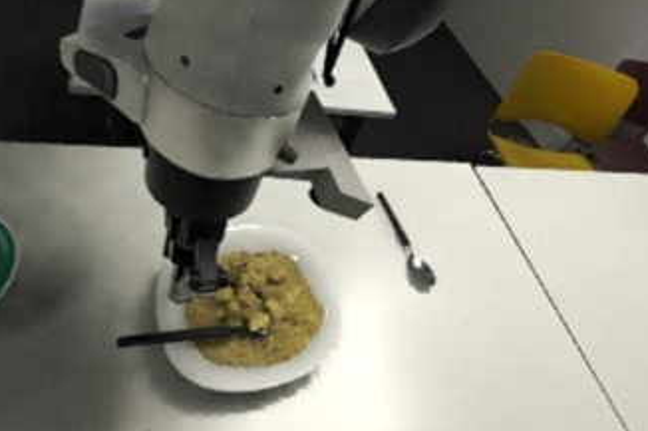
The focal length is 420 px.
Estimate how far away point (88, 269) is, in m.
0.496
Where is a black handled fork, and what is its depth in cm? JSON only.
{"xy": [124, 340], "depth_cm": 40.5}
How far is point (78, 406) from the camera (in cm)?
40.8
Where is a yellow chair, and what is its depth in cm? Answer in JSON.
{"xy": [563, 84], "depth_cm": 147.8}
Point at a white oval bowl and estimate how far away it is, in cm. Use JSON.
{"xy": [253, 241], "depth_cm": 55.7}
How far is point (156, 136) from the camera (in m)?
0.220
